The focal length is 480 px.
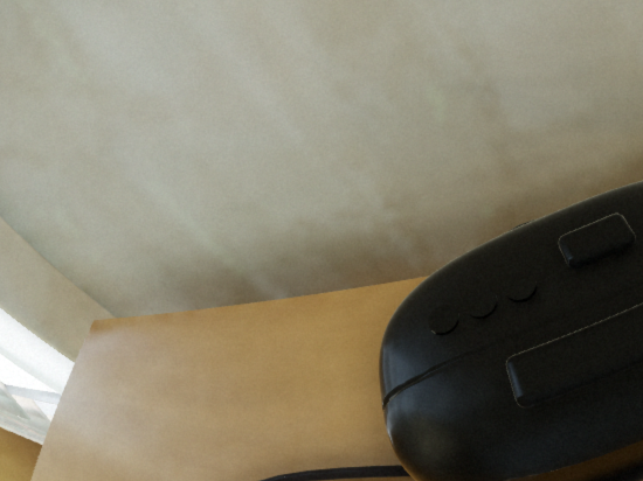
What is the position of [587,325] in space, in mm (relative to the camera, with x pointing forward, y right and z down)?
(78, 48, 17)

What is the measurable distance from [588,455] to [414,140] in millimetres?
125

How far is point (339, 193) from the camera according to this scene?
0.650 feet

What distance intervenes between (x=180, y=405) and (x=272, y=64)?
14.1cm

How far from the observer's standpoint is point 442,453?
0.085 meters

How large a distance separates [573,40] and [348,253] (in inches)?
5.56

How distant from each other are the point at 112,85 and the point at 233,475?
155 mm

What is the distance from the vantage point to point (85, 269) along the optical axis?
31.1 centimetres

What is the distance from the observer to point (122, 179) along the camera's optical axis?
0.225 metres

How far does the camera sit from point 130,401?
21.3 centimetres

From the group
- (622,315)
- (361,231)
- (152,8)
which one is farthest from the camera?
(361,231)

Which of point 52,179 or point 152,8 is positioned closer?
point 152,8

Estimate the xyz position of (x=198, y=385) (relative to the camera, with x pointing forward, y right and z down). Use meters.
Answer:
(0.194, -0.054, 0.061)

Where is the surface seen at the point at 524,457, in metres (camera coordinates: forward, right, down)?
(0.075, 0.034, 0.040)

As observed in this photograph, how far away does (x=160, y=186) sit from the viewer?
8.72 inches

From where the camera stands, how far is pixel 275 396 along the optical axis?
0.167 m

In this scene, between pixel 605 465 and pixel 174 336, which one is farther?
pixel 174 336

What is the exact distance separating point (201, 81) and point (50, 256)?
221 millimetres

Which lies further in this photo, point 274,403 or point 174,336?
point 174,336

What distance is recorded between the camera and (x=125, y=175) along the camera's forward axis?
222mm

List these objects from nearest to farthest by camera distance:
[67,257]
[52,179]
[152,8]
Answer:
[152,8] < [52,179] < [67,257]

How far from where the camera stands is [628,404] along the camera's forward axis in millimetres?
67
